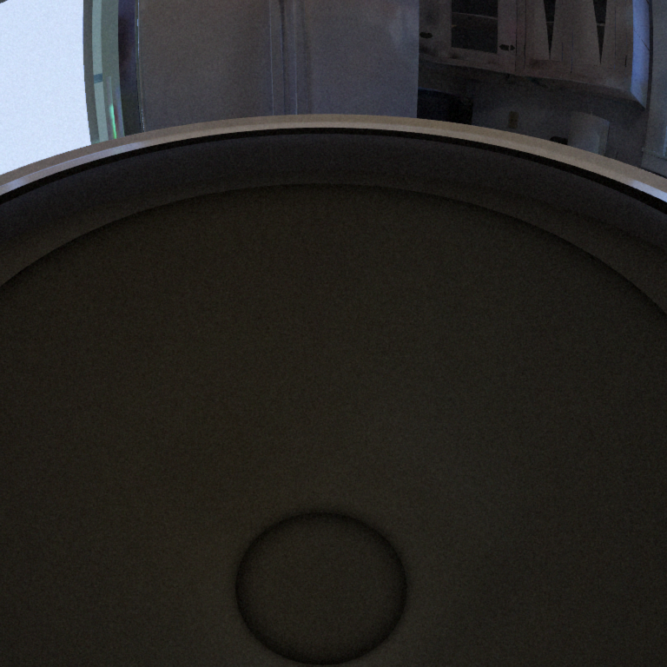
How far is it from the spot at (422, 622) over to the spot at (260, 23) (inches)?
45.6
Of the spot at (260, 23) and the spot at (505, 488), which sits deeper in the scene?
spot at (260, 23)
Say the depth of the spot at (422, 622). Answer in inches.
2.4
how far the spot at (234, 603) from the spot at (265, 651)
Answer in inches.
0.8
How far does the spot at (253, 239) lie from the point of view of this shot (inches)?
2.5
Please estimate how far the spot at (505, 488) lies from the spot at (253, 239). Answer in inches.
2.6
